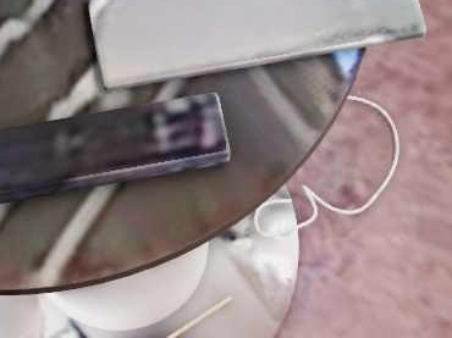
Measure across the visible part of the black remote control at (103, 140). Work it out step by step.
Physical size ≈ 5.0 cm
Endpoints: (98, 112), (111, 184)
Apparent size = √((111 − 98)² + (184 − 112)²) = 73 px
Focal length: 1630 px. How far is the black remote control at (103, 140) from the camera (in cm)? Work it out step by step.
Distance = focal length × physical size ÷ apparent size = 1630 × 5.0 ÷ 73 = 111.6 cm
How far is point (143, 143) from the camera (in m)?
1.086
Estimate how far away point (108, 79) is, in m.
1.118
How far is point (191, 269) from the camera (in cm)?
151.7
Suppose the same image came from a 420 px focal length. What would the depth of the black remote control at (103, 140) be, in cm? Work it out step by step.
Distance = focal length × physical size ÷ apparent size = 420 × 5.0 ÷ 73 = 28.8 cm
